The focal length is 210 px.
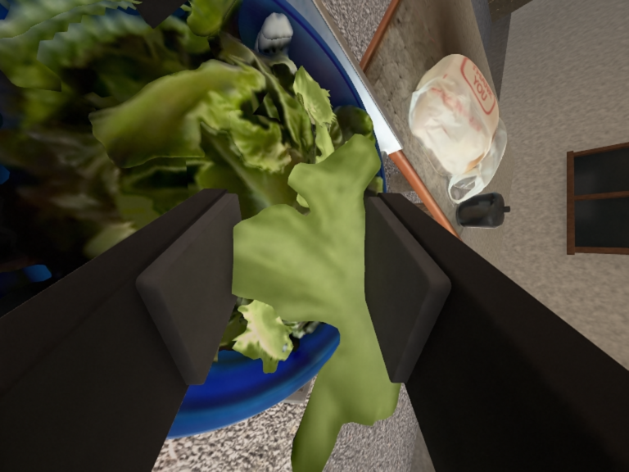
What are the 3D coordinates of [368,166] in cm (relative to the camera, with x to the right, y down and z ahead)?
(1.6, -2.0, 6.1)

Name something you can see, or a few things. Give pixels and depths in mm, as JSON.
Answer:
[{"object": "white plastic bag", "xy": [477, 133], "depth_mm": 597}, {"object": "green lettuce leaf", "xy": [300, 249], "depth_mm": 61}, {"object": "black pot", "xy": [487, 208], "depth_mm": 770}]

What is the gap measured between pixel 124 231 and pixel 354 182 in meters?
0.143

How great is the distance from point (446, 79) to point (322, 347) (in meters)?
0.722

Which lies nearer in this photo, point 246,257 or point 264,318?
point 246,257

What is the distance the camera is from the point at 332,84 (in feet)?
0.694

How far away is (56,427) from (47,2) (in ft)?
0.552

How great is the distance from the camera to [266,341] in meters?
0.168

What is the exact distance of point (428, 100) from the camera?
580 millimetres

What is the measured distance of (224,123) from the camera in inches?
5.14

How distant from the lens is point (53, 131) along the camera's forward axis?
0.111 meters

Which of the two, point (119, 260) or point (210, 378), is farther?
point (210, 378)

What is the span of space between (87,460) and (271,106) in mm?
221

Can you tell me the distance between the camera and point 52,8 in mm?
94

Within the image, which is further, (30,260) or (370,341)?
(30,260)

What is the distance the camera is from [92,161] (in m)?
0.120

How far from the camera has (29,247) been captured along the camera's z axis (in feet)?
0.352

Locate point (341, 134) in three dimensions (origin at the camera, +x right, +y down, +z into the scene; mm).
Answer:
(28, -105, 220)
